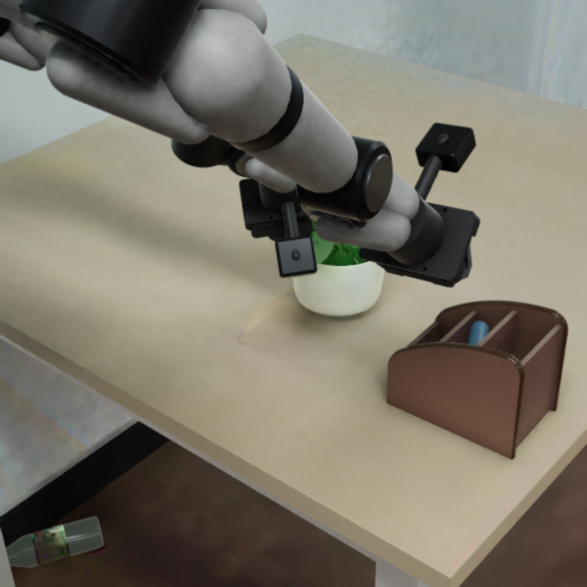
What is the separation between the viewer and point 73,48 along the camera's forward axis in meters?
0.59

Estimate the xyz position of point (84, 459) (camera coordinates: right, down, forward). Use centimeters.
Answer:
(-41.4, 33.0, 209.8)

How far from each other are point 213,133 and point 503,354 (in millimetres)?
476

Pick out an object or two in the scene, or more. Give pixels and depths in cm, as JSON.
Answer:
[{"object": "brown organizer", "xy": [476, 393], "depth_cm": 107.8}, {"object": "clear bottle", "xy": [60, 543], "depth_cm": 196.9}]

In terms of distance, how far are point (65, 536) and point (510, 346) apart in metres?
1.14

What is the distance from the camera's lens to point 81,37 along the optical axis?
565 mm

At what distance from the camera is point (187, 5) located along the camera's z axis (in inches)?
23.32

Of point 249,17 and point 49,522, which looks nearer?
point 249,17

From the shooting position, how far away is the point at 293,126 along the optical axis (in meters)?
0.69

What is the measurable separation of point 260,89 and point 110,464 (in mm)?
1629

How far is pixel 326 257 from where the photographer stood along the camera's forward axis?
1.21 m

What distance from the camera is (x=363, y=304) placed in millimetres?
1287

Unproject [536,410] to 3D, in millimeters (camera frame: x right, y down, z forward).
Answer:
(256, 123, 1115)

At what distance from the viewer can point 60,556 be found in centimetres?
197.6

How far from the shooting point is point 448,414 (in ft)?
3.66

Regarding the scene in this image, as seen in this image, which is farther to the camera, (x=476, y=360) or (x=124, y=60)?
(x=476, y=360)

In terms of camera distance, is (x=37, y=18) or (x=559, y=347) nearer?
(x=37, y=18)

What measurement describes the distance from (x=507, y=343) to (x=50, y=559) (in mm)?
1174
